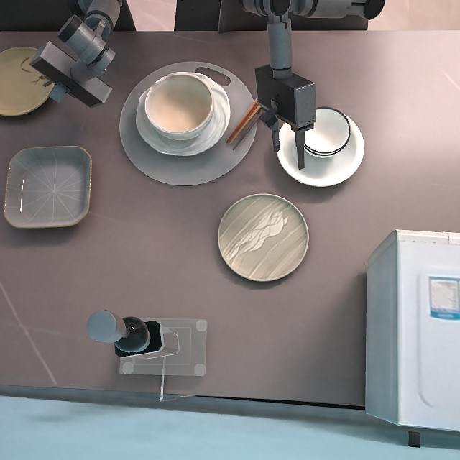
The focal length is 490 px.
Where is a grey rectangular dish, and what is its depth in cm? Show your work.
Pixel: (60, 185)
Edges: (5, 187), (90, 187)
Span in the image = 90 - 5 = 85 px
Real span ≈ 19.9 cm
Depth = focal length × real span / span in the image = 490 × 19.9 / 85 = 114.7 cm
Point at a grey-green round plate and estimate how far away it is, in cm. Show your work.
Pixel: (277, 229)
Edges: (231, 205), (294, 269)
Span in the image = √((294 - 231)² + (269 - 205)²) = 90 px
Real span ≈ 20.2 cm
Depth = focal length × real span / span in the image = 490 × 20.2 / 90 = 110.0 cm
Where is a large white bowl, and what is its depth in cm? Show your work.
Pixel: (182, 108)
Edges: (144, 106), (214, 106)
Span in the image = 214 - 144 = 70 px
Real span ≈ 15.9 cm
Depth = focal length × real span / span in the image = 490 × 15.9 / 70 = 111.3 cm
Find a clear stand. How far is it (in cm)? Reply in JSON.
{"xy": [135, 336], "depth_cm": 72.7}
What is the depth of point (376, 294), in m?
0.928
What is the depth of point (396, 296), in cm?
78.7
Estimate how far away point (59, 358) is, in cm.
105.4
